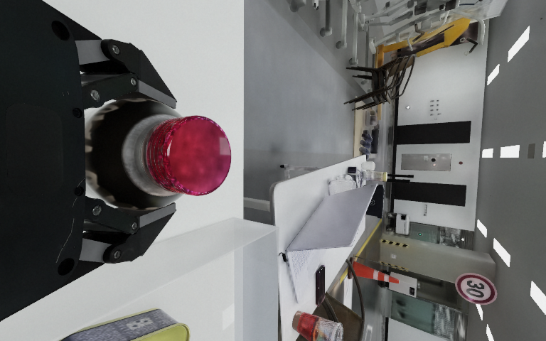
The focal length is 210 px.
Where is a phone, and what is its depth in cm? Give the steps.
Pixel: (321, 278)
Endpoints: (320, 266), (320, 305)
Span in the image = 305 - 266 = 39 px
True span: about 16.8 cm
Depth = focal length * true span / span in the image = 210 * 16.8 / 39 = 90.5 cm
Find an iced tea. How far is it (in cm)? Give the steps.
Pixel: (301, 325)
Endpoints: (292, 322), (342, 336)
Span in the image = sqrt((342 - 292)^2 + (336 - 322)^2) = 52 px
True span: about 17.2 cm
Depth = focal length * true span / span in the image = 210 * 17.2 / 52 = 69.5 cm
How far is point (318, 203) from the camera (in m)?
0.896
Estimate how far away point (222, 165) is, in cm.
10.8
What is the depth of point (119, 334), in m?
0.183
